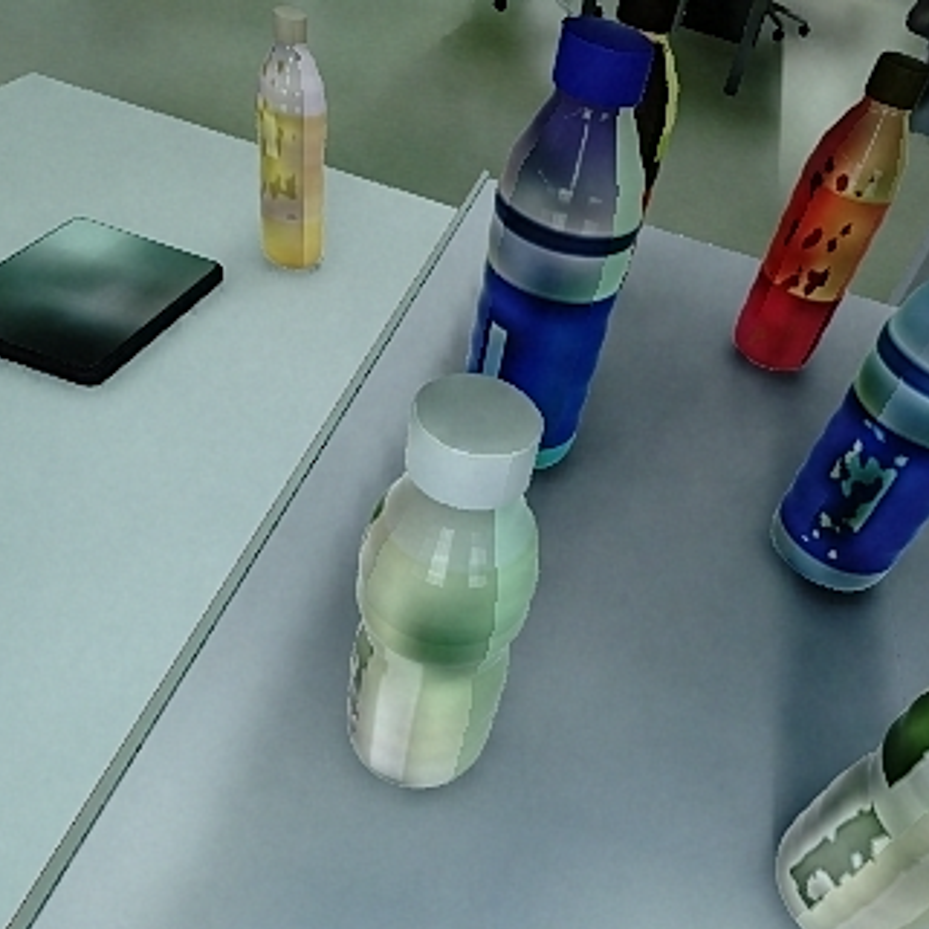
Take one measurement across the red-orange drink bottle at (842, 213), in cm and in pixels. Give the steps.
True size ~ 6.2 cm
Opposite edges: (793, 188), (878, 231)
Size in pixels = sqrt((878 - 793)**2 + (231 - 188)**2) = 95 px
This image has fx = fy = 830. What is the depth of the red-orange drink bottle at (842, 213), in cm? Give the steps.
Distance = focal length * true size / size in pixels = 830 * 6.2 / 95 = 54.2 cm
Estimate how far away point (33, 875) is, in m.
0.452
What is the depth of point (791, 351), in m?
0.612
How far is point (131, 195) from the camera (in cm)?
93.5
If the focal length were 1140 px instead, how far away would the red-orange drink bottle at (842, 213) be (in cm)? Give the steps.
Distance = focal length * true size / size in pixels = 1140 * 6.2 / 95 = 74.4 cm
